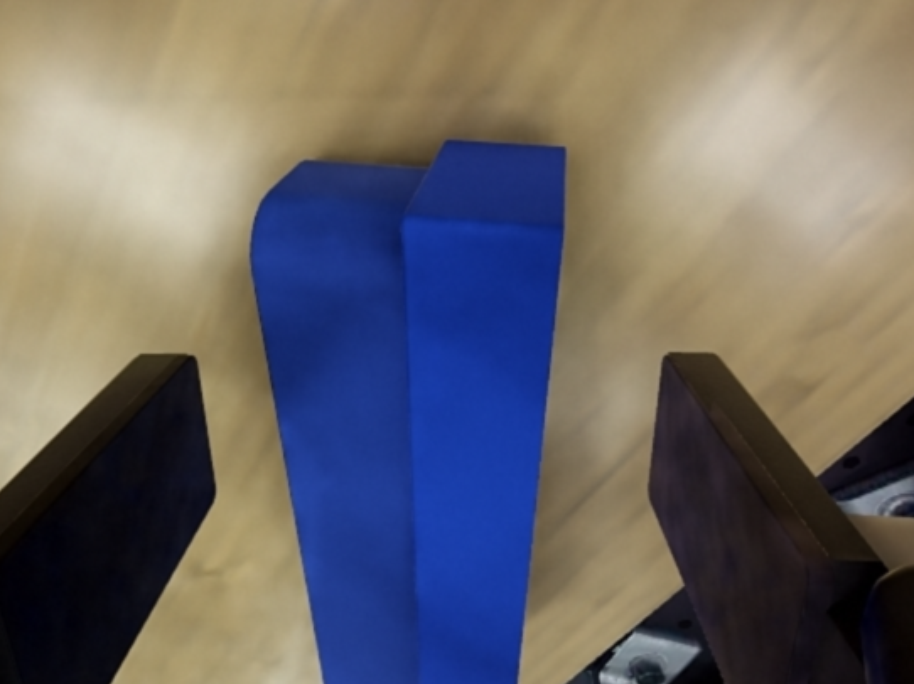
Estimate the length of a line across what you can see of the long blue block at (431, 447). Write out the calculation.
True size ≈ 3.9 cm
Edge pixels: (280, 432), (541, 459)
Size in pixels = √((541 - 280)² + (459 - 432)²) = 262 px
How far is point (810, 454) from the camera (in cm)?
13.9
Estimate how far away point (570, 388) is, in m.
0.128
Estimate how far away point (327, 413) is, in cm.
9.4
